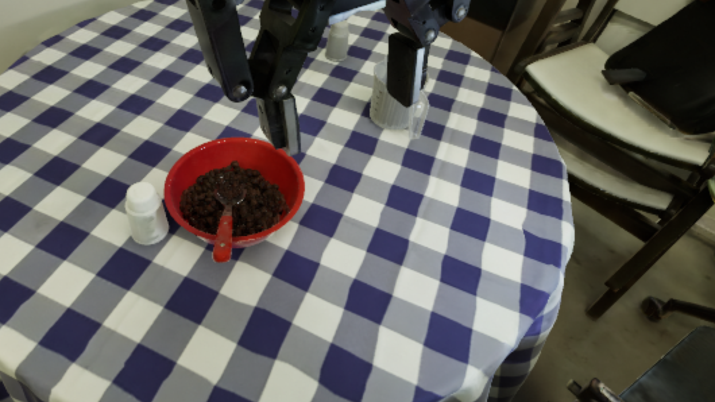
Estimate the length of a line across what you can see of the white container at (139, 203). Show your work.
Actual span: about 3.9 cm
Edges: (128, 217), (164, 209)
Apparent span = sqrt((164 - 128)^2 + (217 - 209)^2) = 37 px
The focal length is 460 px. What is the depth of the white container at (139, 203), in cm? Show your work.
Distance = focal length * actual span / apparent span = 460 * 3.9 / 37 = 48.5 cm
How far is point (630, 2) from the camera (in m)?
1.310
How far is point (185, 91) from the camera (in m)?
0.757
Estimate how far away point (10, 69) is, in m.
0.770
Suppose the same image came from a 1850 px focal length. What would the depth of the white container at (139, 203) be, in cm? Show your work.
Distance = focal length * actual span / apparent span = 1850 * 3.9 / 37 = 195.0 cm
